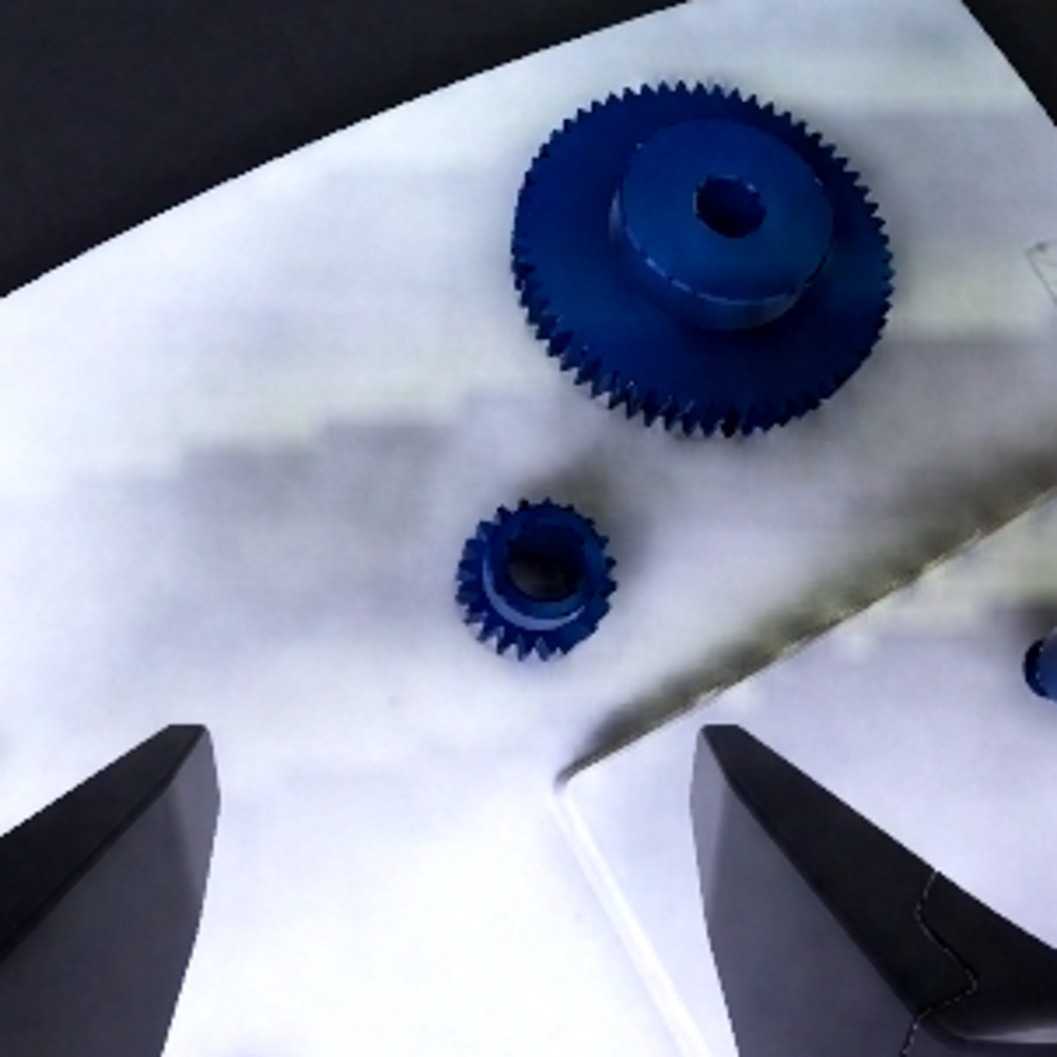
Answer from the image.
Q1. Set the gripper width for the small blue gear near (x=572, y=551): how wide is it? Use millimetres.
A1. Approximately 23 millimetres.

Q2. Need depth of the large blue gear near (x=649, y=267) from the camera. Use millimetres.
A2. Approximately 150 millimetres.

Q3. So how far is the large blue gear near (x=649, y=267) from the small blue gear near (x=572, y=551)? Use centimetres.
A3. Approximately 4 centimetres.

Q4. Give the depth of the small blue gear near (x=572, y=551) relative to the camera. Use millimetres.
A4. Approximately 150 millimetres.

